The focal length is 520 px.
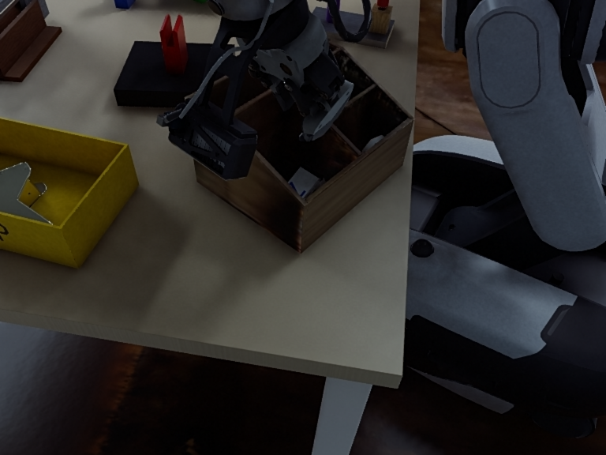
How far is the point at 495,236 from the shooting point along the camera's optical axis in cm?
110.8

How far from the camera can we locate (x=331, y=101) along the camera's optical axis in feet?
1.441

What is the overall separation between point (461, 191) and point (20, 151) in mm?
1040

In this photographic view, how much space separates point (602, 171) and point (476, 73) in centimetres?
30.2

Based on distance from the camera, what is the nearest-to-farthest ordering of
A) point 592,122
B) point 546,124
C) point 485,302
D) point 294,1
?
point 294,1 → point 546,124 → point 592,122 → point 485,302

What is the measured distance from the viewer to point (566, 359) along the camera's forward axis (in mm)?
947

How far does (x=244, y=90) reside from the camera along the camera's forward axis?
1.928 feet

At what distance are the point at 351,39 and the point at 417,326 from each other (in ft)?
2.655

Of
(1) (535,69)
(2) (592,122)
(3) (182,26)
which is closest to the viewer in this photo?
(3) (182,26)

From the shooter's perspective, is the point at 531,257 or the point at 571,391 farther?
the point at 531,257

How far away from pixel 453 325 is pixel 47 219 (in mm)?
758

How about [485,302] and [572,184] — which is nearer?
[572,184]

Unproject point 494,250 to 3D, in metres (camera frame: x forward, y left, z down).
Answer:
(1.133, -0.419, 0.049)

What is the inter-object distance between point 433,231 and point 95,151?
1.038 m

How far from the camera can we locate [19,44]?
764mm

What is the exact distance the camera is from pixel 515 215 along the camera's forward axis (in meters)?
1.146

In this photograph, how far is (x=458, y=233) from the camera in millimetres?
1240

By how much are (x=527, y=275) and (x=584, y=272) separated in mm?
283

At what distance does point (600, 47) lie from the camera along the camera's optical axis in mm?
785

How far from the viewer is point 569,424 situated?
1112 millimetres

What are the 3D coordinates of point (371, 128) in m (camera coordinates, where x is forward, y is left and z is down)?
(0.643, -0.085, -0.123)

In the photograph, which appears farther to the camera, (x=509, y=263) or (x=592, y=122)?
(x=509, y=263)

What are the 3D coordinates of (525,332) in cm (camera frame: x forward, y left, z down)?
(97.4, -41.7, 19.7)
